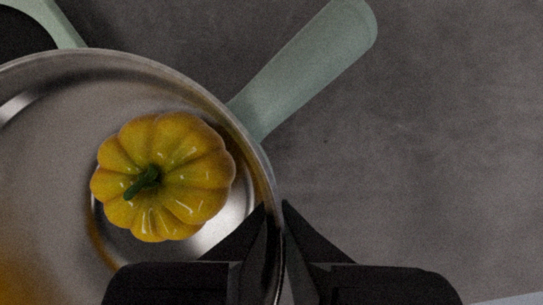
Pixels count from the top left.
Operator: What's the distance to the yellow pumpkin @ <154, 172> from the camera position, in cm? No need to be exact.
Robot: 12 cm.
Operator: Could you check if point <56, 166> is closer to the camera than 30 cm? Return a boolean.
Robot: True
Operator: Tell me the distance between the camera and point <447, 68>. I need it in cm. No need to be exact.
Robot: 31 cm.
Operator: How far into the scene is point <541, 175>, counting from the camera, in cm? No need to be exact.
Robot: 31 cm.
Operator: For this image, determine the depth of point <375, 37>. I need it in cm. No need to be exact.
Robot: 11 cm.
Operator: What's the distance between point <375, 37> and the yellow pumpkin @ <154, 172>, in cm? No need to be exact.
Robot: 13 cm.
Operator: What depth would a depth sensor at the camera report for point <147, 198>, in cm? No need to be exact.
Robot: 12 cm.
